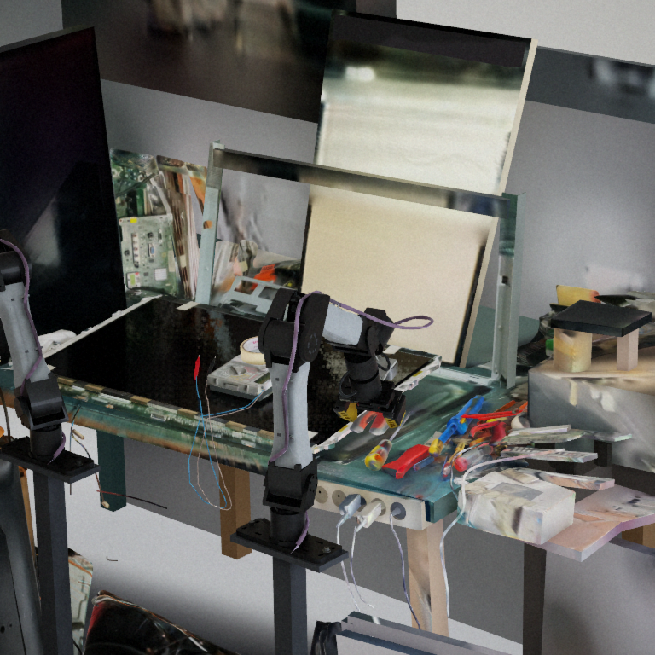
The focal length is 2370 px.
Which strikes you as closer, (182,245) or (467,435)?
(467,435)

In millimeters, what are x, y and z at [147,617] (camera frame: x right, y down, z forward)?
(-396, 638, 5205)

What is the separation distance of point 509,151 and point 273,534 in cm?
119.2

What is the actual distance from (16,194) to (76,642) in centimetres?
99.1

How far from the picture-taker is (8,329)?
4555 mm

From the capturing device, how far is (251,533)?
13.847ft

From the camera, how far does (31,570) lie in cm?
493.6

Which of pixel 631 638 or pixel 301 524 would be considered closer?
pixel 301 524

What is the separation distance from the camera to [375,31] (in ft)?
16.899

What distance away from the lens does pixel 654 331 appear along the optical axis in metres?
4.684

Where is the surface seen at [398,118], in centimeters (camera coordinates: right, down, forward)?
(15.4, -45.0, 511.6)

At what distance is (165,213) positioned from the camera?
5.520 metres

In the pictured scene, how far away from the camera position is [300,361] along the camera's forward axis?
406.7cm

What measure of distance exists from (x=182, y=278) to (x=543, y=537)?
4.862 feet

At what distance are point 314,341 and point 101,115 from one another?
139.8cm

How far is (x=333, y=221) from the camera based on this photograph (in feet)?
17.058
